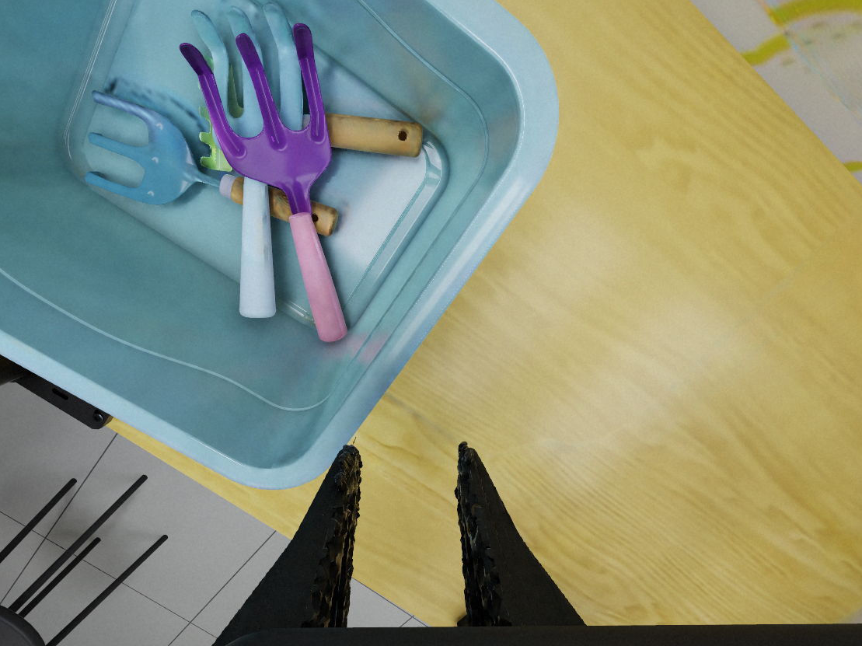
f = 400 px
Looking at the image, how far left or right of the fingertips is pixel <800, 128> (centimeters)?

Right by 29.1 centimetres

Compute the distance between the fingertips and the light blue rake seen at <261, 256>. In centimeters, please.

21.9 centimetres

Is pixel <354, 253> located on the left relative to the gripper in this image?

Yes

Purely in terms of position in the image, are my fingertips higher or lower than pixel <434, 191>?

Lower

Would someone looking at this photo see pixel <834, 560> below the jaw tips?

Yes

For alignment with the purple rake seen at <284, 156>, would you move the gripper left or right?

Left

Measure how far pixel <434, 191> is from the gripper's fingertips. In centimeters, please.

25.1 centimetres

